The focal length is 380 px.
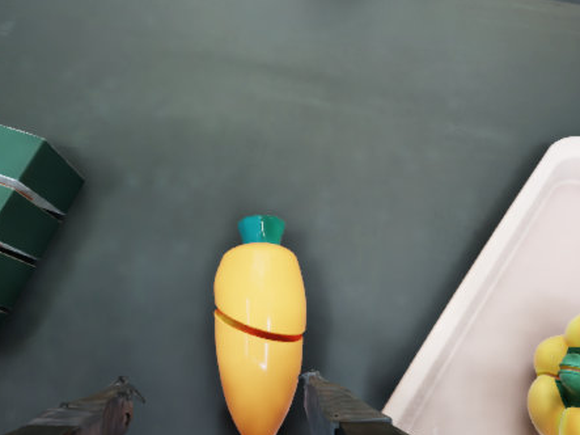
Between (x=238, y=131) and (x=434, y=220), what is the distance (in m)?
0.108

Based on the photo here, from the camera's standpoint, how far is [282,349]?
0.131m

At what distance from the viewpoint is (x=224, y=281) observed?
0.140 m

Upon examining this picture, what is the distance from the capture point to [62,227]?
0.586 feet

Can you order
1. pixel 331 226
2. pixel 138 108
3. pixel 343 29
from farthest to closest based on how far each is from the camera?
1. pixel 343 29
2. pixel 138 108
3. pixel 331 226

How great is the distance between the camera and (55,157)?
0.531 feet

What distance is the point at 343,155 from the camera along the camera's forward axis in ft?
0.648

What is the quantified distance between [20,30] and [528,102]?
298 millimetres

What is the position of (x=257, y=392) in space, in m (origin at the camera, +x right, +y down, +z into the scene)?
(-0.011, 0.059, 0.126)

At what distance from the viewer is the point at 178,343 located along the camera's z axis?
0.160m

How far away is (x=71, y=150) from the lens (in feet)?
0.639

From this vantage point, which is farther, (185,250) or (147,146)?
(147,146)

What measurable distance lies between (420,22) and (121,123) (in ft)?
0.603

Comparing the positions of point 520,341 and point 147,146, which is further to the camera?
point 147,146

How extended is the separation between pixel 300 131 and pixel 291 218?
0.050 metres

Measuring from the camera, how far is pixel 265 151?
0.647ft

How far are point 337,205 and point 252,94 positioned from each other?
8.0 cm

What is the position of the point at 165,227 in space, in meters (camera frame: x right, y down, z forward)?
(-0.061, 0.005, 0.180)

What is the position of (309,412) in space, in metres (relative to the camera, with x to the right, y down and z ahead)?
(0.005, 0.054, 0.104)

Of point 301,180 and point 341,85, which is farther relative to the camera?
point 341,85

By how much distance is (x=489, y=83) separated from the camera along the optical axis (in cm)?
21.7

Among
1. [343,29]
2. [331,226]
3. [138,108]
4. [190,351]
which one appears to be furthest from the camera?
[343,29]
